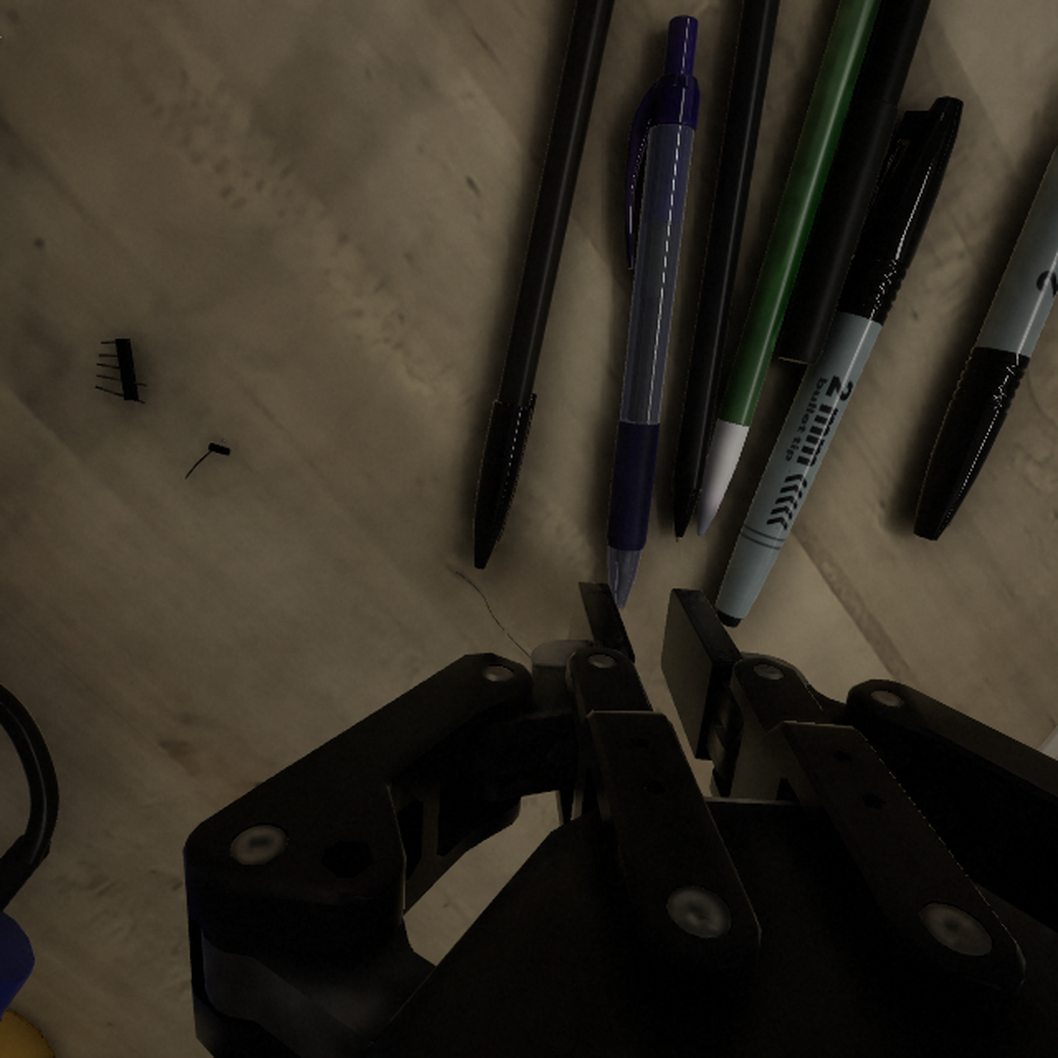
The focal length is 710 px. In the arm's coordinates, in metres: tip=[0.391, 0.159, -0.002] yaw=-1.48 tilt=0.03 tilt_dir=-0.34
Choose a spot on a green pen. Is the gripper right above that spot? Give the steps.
Green pen: at (847, 22)
Where the gripper would land: (618, 588)
Gap right in the picture ≈ 0.035 m
Gap up in the picture ≈ 0.136 m
Picture right, in the arm's axes = (cos(yaw), sin(yaw)) = (cos(-1.48), sin(-1.48)) = (0.091, -0.996)
Picture up, in the arm's axes = (-sin(yaw), cos(yaw)) = (0.996, 0.091)
Move = gap right · picture right + gap up · picture up = 0.035 · (0.091, -0.996) + 0.136 · (0.996, 0.091) = (0.139, -0.022) m
Goal = tip + move = (0.391, 0.159) + (0.139, -0.022) = (0.530, 0.137) m
Length of the move = √(0.139² + (-0.022)²) = 0.141 m
Lined up (within 0.02 m)? 0.141 ≥ 0.02, so no
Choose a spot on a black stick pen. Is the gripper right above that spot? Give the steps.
Black stick pen: at (683, 490)
Where the gripper would land: (618, 588)
Gap right in the picture ≈ 0.014 m
Gap up in the picture ≈ 0.028 m
Picture right, in the arm's axes = (cos(yaw), sin(yaw)) = (cos(-1.48), sin(-1.48)) = (0.091, -0.996)
Picture up, in the arm's axes = (-sin(yaw), cos(yaw)) = (0.996, 0.091)
Move = gap right · picture right + gap up · picture up = 0.014 · (0.091, -0.996) + 0.028 · (0.996, 0.091) = (0.029, -0.011) m
Goal = tip + move = (0.391, 0.159) + (0.029, -0.011) = (0.420, 0.148) m
Length of the move = √(0.029² + (-0.011)²) = 0.031 m
Lined up (within 0.02 m)? 0.031 ≥ 0.02, so no
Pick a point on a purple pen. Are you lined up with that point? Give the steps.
Purple pen: at (667, 109)
Where the gripper would land: (618, 588)
Gap right in the picture ≈ -0.004 m
Gap up in the picture ≈ 0.115 m
Picture right, in the arm's axes = (cos(yaw), sin(yaw)) = (cos(-1.48), sin(-1.48)) = (0.091, -0.996)
Picture up, in the arm's axes = (-sin(yaw), cos(yaw)) = (0.996, 0.091)
Move = gap right · picture right + gap up · picture up = -0.004 · (0.091, -0.996) + 0.115 · (0.996, 0.091) = (0.114, 0.014) m
Goal = tip + move = (0.391, 0.159) + (0.114, 0.014) = (0.505, 0.173) m
Length of the move = √(0.114² + 0.014²) = 0.115 m
Lined up (within 0.02 m)? 0.115 ≥ 0.02, so no
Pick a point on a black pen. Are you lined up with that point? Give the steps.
Black pen: at (577, 58)
Where the gripper would land: (618, 588)
Gap right in the picture ≈ -0.025 m
Gap up in the picture ≈ 0.124 m
Picture right, in the arm's axes = (cos(yaw), sin(yaw)) = (cos(-1.48), sin(-1.48)) = (0.091, -0.996)
Picture up, in the arm's axes = (-sin(yaw), cos(yaw)) = (0.996, 0.091)
Move = gap right · picture right + gap up · picture up = -0.025 · (0.091, -0.996) + 0.124 · (0.996, 0.091) = (0.121, 0.036) m
Goal = tip + move = (0.391, 0.159) + (0.121, 0.036) = (0.512, 0.195) m
Length of the move = √(0.121² + 0.036²) = 0.126 m
Lined up (within 0.02 m)? 0.126 ≥ 0.02, so no
